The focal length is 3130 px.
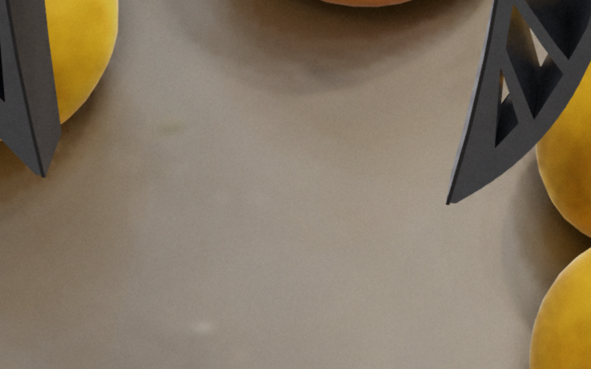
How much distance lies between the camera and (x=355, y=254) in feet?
2.26

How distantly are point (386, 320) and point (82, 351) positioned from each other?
0.07 metres

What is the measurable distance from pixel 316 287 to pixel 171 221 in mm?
38

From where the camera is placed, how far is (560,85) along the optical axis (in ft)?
1.78

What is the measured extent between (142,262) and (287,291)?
33 millimetres

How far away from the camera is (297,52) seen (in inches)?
28.91

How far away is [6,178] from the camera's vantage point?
2.319ft

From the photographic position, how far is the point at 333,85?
727 millimetres

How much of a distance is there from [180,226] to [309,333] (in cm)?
4.3

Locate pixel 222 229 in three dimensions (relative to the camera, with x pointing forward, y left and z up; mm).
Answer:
(696, 16, -10)

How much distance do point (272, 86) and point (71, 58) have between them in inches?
2.09

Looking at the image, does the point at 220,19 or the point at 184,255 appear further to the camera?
the point at 220,19

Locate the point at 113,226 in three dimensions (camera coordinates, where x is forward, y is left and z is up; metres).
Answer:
(0.696, 0.041, -0.009)

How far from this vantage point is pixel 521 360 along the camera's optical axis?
0.67 m

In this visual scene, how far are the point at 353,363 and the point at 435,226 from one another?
0.144 feet

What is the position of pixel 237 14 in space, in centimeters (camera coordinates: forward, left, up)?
(74.3, 1.4, 4.0)

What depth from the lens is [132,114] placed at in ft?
2.37

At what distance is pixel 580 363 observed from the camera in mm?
631

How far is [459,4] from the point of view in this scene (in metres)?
0.74

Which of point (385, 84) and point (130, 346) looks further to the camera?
point (385, 84)
